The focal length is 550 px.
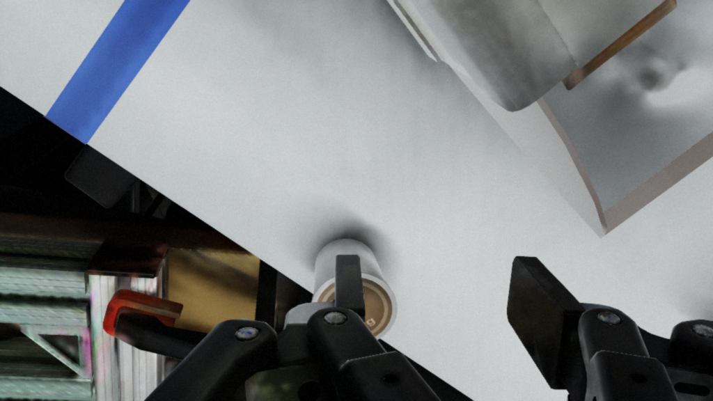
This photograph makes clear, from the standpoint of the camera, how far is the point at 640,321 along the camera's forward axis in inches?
14.45

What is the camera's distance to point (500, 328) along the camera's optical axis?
35.9 cm

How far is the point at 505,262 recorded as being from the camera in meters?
0.340

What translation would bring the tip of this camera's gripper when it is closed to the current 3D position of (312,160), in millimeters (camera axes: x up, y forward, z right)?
(47, 133, -48)

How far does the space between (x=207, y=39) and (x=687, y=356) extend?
0.243 meters

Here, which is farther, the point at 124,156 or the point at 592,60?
the point at 124,156

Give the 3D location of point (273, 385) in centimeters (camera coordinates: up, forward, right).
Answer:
(-3.8, 11.3, -1.7)

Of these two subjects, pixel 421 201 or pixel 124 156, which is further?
pixel 421 201

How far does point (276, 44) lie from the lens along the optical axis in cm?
27.9

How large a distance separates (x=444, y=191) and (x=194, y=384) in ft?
0.780

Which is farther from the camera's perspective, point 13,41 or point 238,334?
point 13,41

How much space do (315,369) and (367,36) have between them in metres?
0.205

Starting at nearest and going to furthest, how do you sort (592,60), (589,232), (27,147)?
(592,60) < (589,232) < (27,147)

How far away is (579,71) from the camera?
9.58 inches

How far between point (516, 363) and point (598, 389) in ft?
0.960

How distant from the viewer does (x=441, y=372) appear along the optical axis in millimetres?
369

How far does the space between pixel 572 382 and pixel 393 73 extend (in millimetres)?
197

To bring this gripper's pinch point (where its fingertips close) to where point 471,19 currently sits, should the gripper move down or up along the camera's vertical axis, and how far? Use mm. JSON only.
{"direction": "up", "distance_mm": 74}

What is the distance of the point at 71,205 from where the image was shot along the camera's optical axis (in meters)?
0.419

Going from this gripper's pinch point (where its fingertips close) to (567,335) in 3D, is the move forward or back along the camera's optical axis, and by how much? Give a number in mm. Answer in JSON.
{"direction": "back", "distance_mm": 39}

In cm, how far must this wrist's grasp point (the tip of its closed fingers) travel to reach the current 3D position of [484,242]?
17.1

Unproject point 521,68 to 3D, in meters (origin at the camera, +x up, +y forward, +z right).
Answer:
(0.037, 0.154, 0.046)

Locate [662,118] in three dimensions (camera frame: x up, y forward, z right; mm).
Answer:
(35, 234, 130)

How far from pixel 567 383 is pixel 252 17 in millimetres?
221

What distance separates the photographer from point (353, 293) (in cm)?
13.8

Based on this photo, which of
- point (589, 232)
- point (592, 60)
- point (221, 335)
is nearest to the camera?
point (221, 335)

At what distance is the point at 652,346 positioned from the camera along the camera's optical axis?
4.86 inches
